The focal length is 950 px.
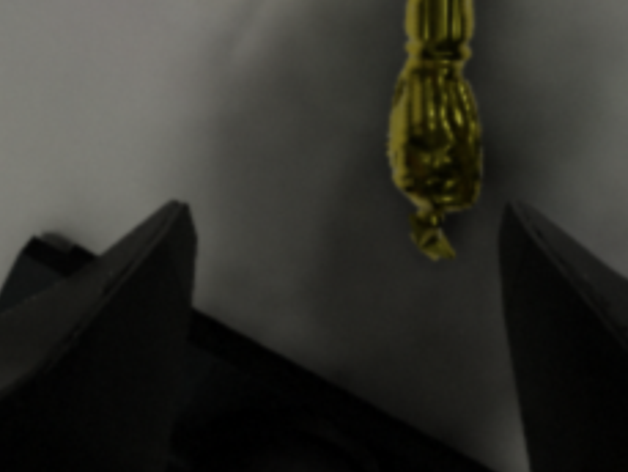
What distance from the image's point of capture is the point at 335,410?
0.949 ft

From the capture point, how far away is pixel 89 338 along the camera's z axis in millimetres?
99

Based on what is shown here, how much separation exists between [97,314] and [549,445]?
60 millimetres

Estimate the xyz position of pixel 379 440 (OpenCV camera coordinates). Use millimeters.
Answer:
(20, 61, 289)

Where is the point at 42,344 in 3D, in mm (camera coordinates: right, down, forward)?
(-26, 10, 92)

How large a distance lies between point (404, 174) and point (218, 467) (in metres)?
0.10

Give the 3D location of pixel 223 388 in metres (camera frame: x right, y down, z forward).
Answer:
(-0.027, 0.045, 0.284)

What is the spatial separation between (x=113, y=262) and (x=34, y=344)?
26mm

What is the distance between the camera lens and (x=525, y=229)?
0.427ft

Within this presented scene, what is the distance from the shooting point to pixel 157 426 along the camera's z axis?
0.431 ft

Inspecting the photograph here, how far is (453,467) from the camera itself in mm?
298

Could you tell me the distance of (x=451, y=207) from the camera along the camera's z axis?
248mm

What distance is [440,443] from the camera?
1.017 feet

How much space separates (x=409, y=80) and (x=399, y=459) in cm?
11.9

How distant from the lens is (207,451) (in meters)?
0.28

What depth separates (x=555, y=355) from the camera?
117mm
